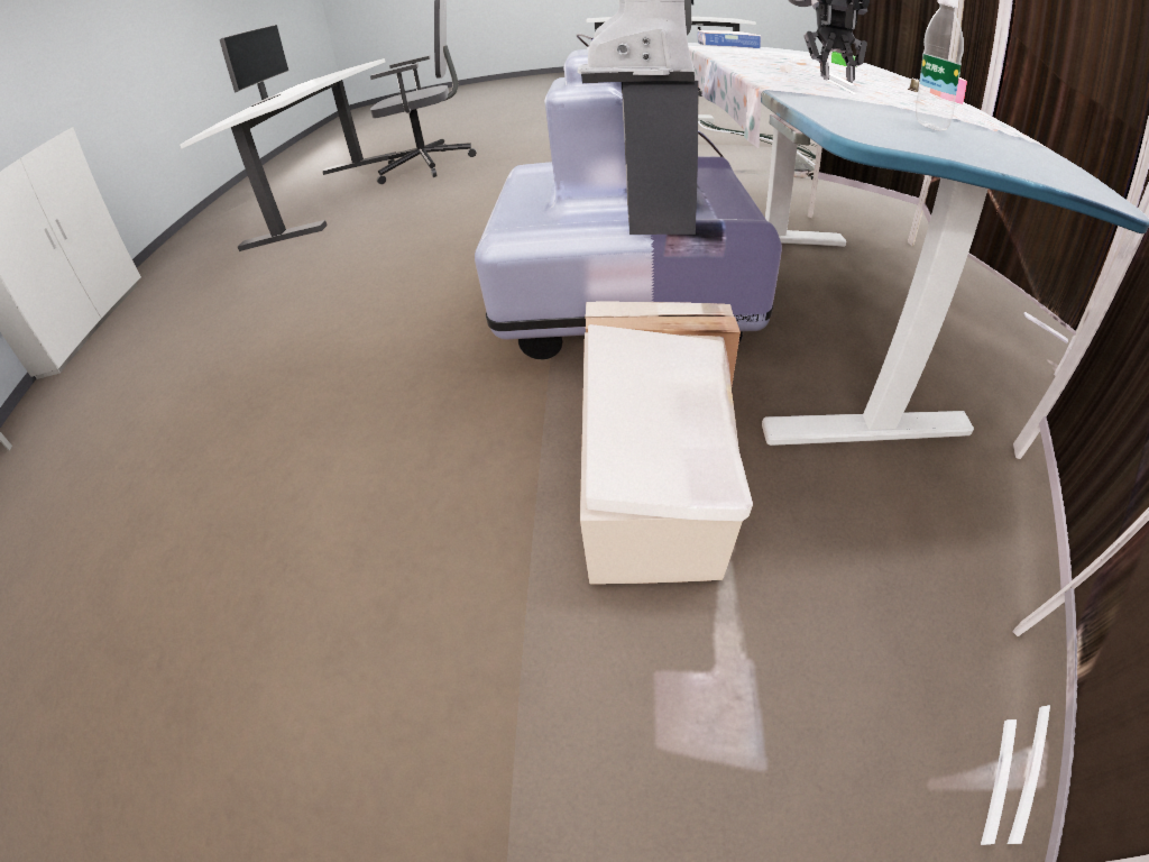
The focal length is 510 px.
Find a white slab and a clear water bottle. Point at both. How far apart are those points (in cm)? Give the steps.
White slab: at (660, 431), depth ≈ 82.1 cm
Clear water bottle: at (938, 33), depth ≈ 45.2 cm
Difference in the image plane ≈ 70.9 cm
Depth difference = 82.1 - 45.2 = 36.9 cm
Total distance = √(difference in the image plane² + depth difference²) = √(70.9² + 36.9²) = 79.9 cm
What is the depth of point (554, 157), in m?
1.079
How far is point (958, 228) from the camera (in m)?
0.679
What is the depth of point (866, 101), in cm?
68.3
